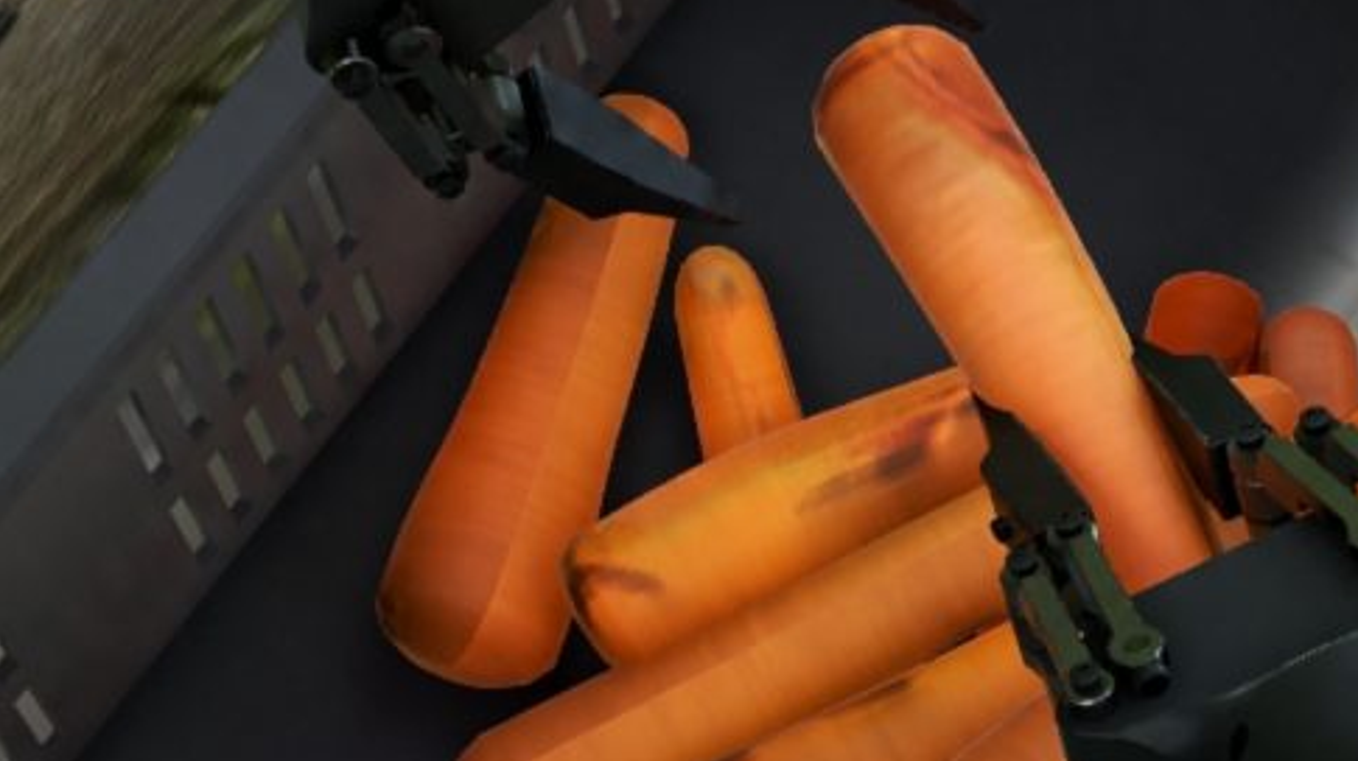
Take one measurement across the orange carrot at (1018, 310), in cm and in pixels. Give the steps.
Physical size ≈ 3.3 cm
Edges: (952, 352), (1091, 265)
Size in pixels = sqrt((1091 - 952)^2 + (352 - 265)^2) = 164 px
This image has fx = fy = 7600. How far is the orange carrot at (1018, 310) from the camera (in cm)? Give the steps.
Distance from the camera = focal length * physical size / size in pixels = 7600 * 3.3 / 164 = 152.9 cm
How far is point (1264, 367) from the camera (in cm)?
178.0
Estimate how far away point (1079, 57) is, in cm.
183.2
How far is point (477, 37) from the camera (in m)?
1.483
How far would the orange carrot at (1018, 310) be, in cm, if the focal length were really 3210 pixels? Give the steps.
Distance from the camera = focal length * physical size / size in pixels = 3210 * 3.3 / 164 = 64.6 cm
